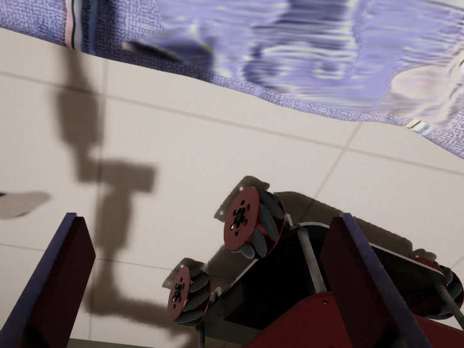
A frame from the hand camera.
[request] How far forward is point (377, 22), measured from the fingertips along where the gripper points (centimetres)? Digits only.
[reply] 17
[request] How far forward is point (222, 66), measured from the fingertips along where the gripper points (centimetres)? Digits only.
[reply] 19
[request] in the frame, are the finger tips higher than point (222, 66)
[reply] Nope.
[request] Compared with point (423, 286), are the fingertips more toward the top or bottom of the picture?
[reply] Top.
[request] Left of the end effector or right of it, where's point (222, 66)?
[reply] right
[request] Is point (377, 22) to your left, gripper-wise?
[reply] Nope.
